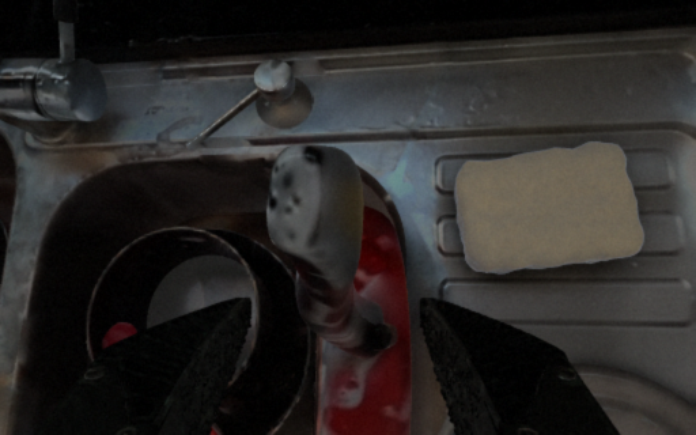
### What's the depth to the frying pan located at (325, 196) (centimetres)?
Approx. 9.0 cm

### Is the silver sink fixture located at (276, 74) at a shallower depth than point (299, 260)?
No

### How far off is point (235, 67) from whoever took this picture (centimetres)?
Approx. 36.3 cm

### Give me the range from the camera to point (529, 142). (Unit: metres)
Approx. 0.326 m

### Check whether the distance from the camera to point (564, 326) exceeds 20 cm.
Yes

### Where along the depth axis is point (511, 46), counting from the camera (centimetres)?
Approx. 33.3 cm

